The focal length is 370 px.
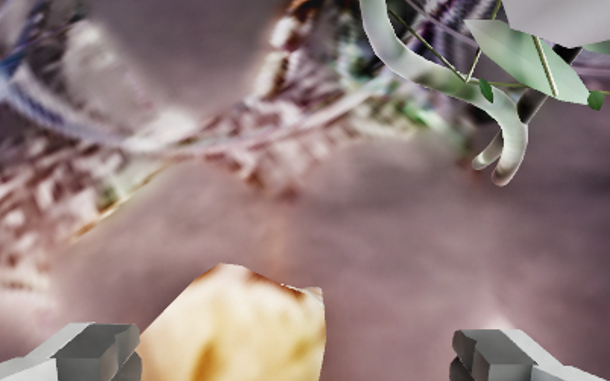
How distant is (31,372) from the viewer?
6.6cm

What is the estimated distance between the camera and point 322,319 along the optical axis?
10.5cm

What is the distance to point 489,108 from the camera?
9.0cm

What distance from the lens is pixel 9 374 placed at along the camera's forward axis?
0.063 metres

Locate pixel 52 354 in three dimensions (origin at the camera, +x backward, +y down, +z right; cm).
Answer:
(-7.0, 3.3, -4.9)

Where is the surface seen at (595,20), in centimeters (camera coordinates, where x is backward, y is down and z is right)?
(-1.5, -0.6, 1.1)

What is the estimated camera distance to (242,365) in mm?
94

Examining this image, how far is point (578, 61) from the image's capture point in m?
0.160

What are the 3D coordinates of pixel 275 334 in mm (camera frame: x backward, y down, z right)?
(-101, 41, -8)

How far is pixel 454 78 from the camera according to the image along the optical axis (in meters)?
0.086

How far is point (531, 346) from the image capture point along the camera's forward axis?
0.076 m

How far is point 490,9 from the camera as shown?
15.6 cm
